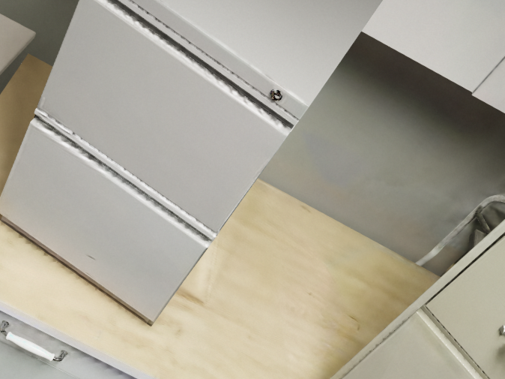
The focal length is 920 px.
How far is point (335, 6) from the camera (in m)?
1.527
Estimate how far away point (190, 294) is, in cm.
194.3
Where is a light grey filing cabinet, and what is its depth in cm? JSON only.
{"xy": [180, 121], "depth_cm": 147.0}
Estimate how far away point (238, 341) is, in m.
1.925
